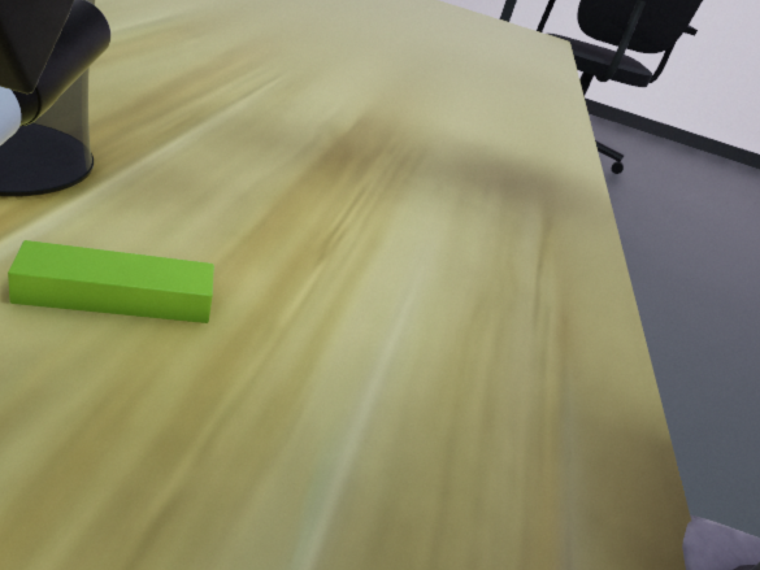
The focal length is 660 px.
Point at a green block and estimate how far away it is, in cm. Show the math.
Pixel: (101, 285)
Endpoints: (9, 271), (212, 291)
Size in the image = sqrt((212 - 9)^2 + (291 - 271)^2) = 204 px
Actual size ≈ 7.2 cm
Distance from the camera = focal length * actual size / size in the image = 660 * 7.2 / 204 = 23.3 cm
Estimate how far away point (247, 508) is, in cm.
19.8
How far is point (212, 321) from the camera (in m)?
0.266
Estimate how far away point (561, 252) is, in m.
0.403
